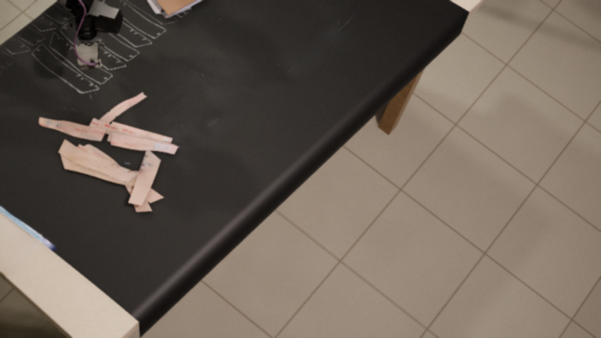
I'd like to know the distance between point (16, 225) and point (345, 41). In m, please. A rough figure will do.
roughly 1.1 m
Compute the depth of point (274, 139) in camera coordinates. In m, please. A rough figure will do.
It's roughly 3.0 m from the lens.
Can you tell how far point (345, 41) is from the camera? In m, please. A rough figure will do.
Point (345, 41) sits about 3.2 m away.
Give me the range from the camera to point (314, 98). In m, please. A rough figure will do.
Around 3.1 m.
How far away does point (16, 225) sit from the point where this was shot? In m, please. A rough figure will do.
Roughly 2.8 m from the viewpoint.
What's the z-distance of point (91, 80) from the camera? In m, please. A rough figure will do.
I'd estimate 3.0 m.
